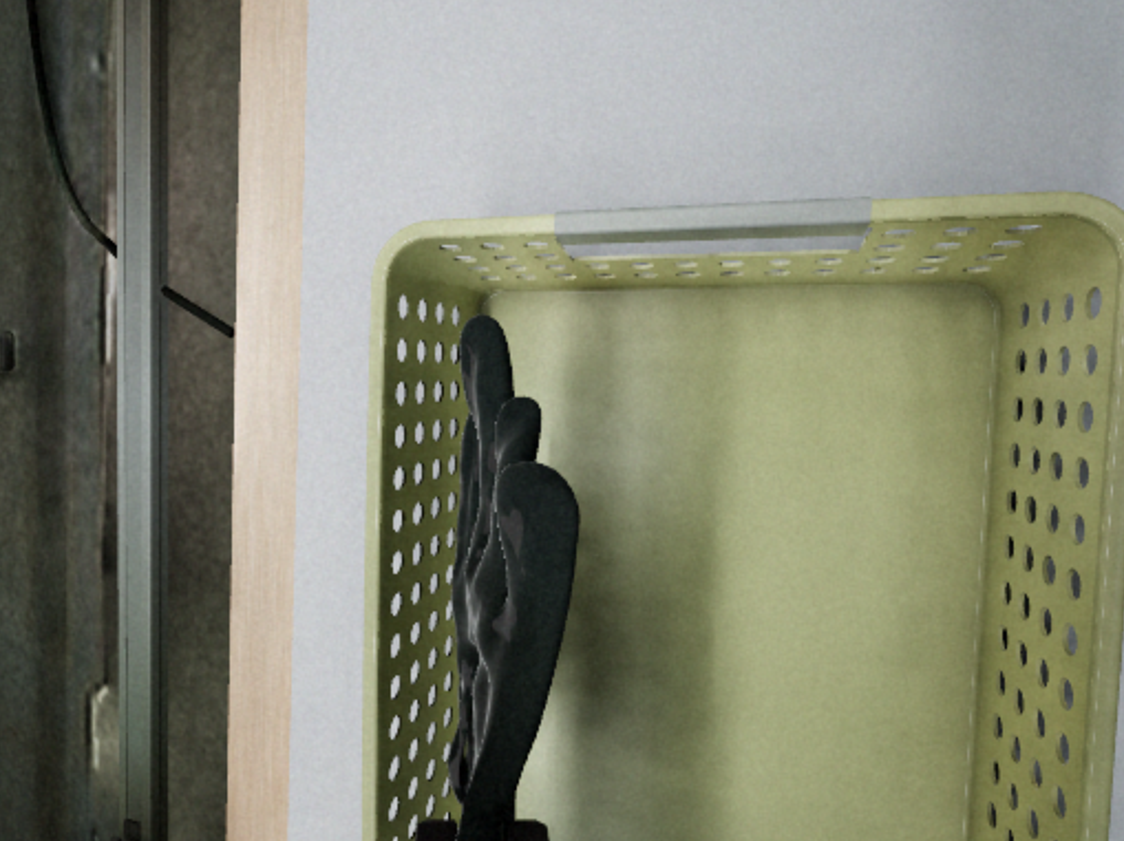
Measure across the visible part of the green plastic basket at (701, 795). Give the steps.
Real span: about 21.1 cm
Edge pixels: (362, 707), (1117, 727)
Apparent span = sqrt((1117 - 362)^2 + (727 - 707)^2) = 755 px
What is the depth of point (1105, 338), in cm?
19.7
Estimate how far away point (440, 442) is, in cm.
30.2
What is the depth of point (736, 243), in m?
0.30
